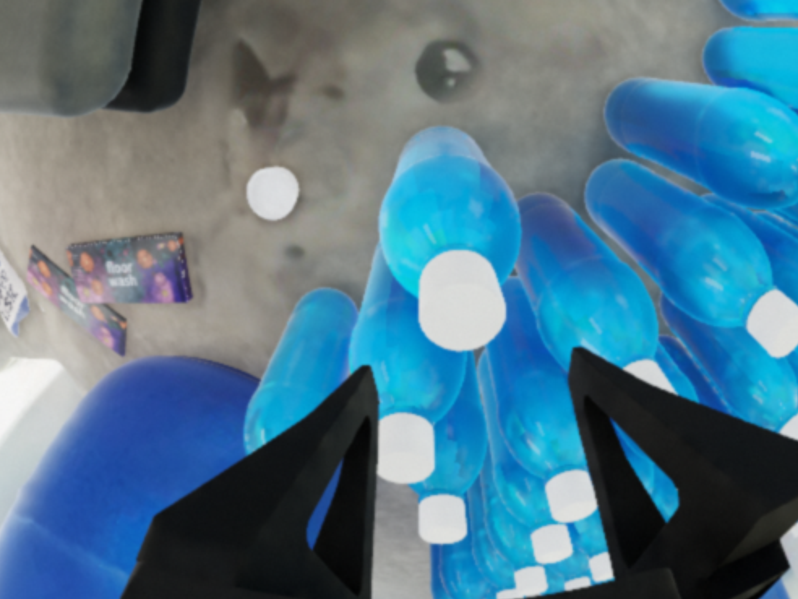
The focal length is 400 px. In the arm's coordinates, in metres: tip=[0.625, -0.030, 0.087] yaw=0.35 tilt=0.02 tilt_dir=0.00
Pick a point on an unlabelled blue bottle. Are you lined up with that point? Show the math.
Unlabelled blue bottle: pixel (758, 163)
Where the gripper would land: (465, 321)
Gap right in the picture ≈ 0.166 m
Gap up in the picture ≈ 0.044 m
Picture right, in the arm's axes = (cos(yaw), sin(yaw)) = (cos(0.35), sin(0.35)) = (0.939, 0.343)
Picture up, in the arm's axes = (-sin(yaw), cos(yaw)) = (-0.343, 0.939)
Move = gap right · picture right + gap up · picture up = 0.166 · (0.939, 0.343) + 0.044 · (-0.343, 0.939) = (0.141, 0.098) m
Goal = tip + move = (0.625, -0.030) + (0.141, 0.098) = (0.766, 0.068) m
Length of the move = √(0.141² + 0.098²) = 0.172 m
Lined up (within 0.02 m)? 0.172 ≥ 0.02, so no
